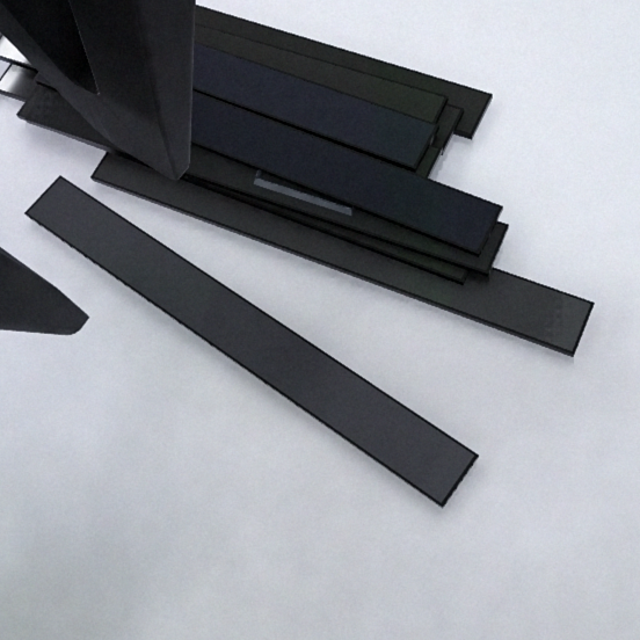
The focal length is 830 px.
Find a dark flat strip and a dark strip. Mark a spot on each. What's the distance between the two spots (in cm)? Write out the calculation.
Dark flat strip: at (502, 296), depth ≈ 12.5 cm
Dark strip: at (311, 378), depth ≈ 12.4 cm
Difference across the image ≈ 3.1 cm
Depth difference = 12.5 − 12.4 = 0.1 cm
Straight-line distance = √(difference across the image² + depth difference²) = √(3.1² + 0.1²) = 3.1 cm
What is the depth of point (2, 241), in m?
0.141
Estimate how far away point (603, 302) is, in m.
0.125
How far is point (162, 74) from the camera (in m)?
0.081
